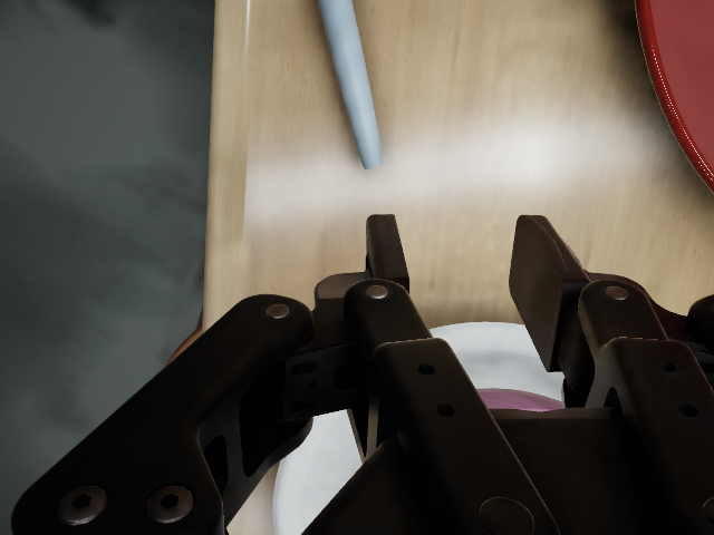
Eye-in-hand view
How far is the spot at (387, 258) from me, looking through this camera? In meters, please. The spot at (387, 258) lies at roughly 0.141 m from the camera.
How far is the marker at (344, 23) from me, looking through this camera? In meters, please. The marker at (344, 23) lies at roughly 0.223 m from the camera.
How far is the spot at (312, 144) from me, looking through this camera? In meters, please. The spot at (312, 144) lies at roughly 0.244 m from the camera.
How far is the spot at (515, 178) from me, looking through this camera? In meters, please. The spot at (515, 178) lies at roughly 0.253 m from the camera.
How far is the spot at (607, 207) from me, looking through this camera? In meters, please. The spot at (607, 207) lies at roughly 0.258 m from the camera.
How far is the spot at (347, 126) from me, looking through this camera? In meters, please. The spot at (347, 126) lies at roughly 0.243 m from the camera.
